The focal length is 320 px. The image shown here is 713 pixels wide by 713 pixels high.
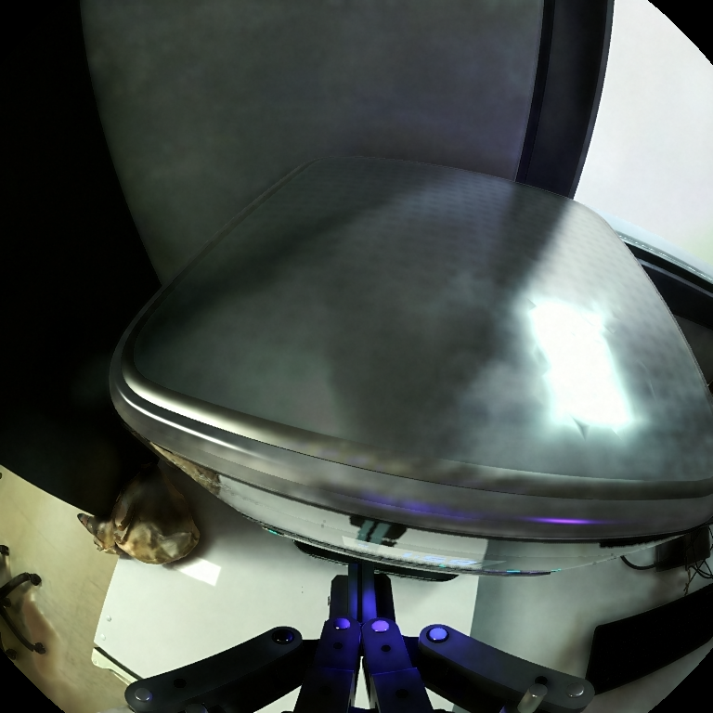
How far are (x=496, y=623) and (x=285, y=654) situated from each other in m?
0.515

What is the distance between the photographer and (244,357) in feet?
0.226

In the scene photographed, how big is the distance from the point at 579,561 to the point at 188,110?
0.391 m

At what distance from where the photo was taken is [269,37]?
0.147m

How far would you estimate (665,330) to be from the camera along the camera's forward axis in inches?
3.07

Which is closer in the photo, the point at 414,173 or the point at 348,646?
the point at 348,646

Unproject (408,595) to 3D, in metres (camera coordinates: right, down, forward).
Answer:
(0.063, 0.287, 0.302)

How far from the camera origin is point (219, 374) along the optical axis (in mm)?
66

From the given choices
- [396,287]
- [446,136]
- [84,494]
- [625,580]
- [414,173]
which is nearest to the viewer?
[396,287]

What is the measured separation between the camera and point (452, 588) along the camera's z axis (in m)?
0.305

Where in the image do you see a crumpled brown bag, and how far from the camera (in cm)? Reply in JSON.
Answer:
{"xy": [144, 507], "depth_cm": 30.2}

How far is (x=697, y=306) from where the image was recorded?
289mm

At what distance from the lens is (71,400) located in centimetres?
25.7

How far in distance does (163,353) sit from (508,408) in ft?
0.267

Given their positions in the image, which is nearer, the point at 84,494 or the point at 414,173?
the point at 414,173

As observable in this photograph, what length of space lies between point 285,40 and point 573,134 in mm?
286

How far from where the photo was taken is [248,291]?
8.4cm

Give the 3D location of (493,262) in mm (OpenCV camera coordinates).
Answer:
(45, -31, 95)
